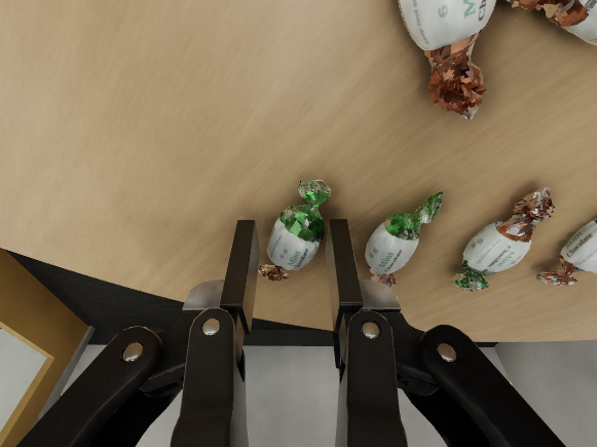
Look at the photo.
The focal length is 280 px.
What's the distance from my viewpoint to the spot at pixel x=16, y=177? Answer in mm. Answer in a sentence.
Relative to the camera, the spot at pixel x=16, y=177 sits at a depth of 104 millimeters.
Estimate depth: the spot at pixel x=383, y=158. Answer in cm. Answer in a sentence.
In camera coordinates, the spot at pixel x=383, y=158 has a depth of 9.9 centimeters.
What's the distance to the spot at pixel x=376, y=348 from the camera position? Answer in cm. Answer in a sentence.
The spot at pixel x=376, y=348 has a depth from the camera of 7.5 centimeters.
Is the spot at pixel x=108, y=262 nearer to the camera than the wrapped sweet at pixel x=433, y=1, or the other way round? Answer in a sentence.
Between the wrapped sweet at pixel x=433, y=1 and the spot at pixel x=108, y=262, the one more in the foreground is the wrapped sweet at pixel x=433, y=1.
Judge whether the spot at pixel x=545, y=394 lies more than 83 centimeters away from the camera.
Yes
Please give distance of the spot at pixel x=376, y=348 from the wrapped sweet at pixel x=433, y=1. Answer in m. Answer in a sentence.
Measured in 3D, the distance from the spot at pixel x=376, y=348 to the wrapped sweet at pixel x=433, y=1 is 0.081 meters.
